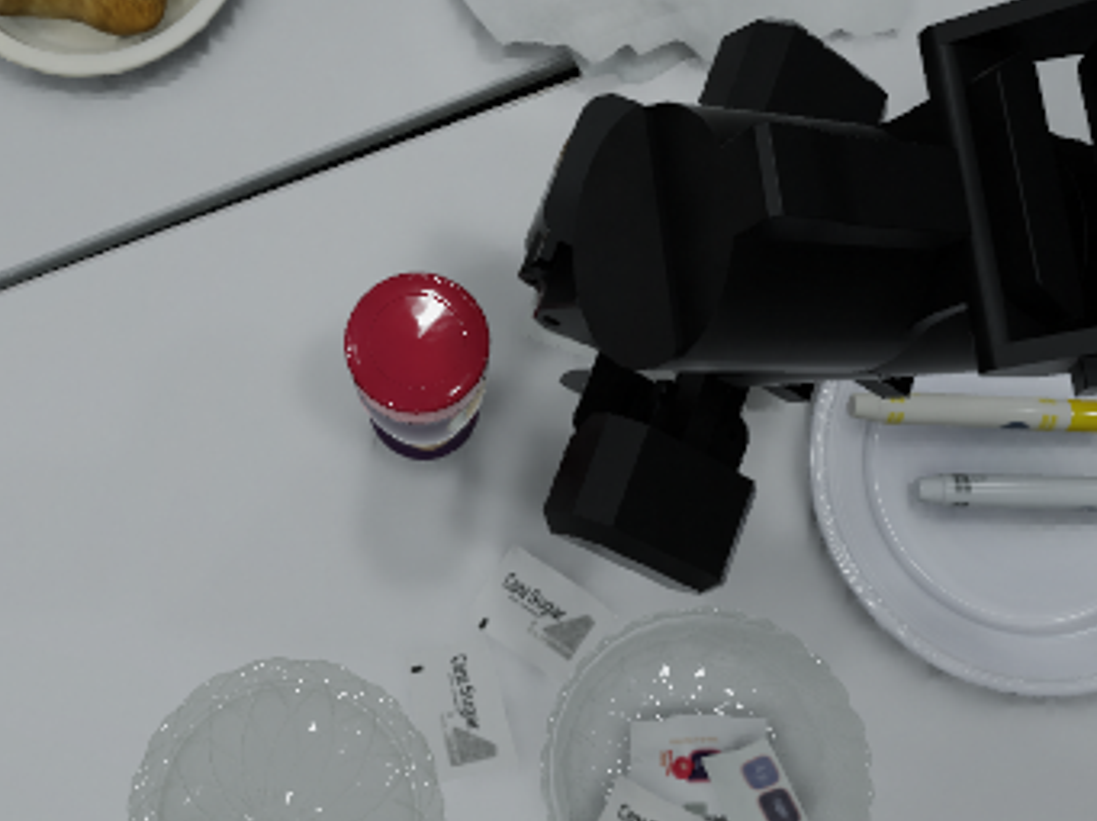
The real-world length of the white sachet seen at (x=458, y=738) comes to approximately 2.1 inches.
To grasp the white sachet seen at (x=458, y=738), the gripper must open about 1.5 inches.
